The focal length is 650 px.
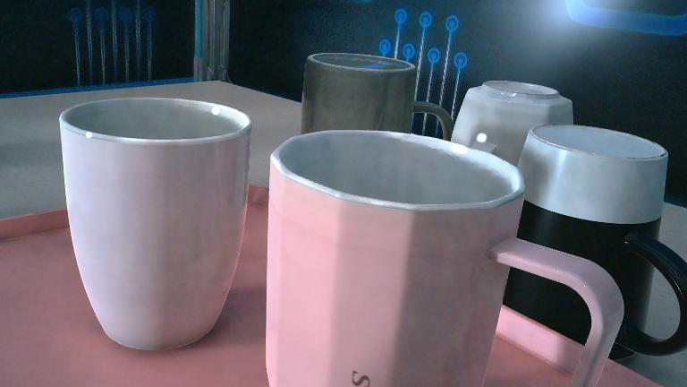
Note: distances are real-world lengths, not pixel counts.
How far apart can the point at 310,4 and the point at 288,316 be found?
29.07 inches

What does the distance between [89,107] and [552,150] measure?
8.59 inches

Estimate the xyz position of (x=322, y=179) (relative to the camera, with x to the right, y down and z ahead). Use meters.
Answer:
(-0.008, -0.005, 0.247)

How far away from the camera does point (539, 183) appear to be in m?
0.320

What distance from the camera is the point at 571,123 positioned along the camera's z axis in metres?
0.402

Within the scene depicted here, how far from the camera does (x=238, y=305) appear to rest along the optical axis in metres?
0.341

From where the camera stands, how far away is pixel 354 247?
18.1cm

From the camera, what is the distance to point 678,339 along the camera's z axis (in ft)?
0.939

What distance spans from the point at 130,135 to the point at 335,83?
0.480 ft

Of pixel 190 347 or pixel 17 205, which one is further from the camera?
pixel 17 205

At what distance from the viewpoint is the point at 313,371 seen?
202 millimetres

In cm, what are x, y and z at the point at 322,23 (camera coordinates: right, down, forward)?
(-2.8, -22.7, 87.4)

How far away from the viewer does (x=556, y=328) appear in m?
0.322

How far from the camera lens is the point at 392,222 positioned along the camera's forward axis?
0.176m

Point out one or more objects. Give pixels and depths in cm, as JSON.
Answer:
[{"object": "pale pink mug", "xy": [142, 159], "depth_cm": 25.1}]

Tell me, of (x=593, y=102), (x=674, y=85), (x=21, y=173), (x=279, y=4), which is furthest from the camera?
(x=279, y=4)

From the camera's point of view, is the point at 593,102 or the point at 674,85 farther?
the point at 593,102

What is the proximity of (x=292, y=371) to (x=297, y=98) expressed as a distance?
2.453ft
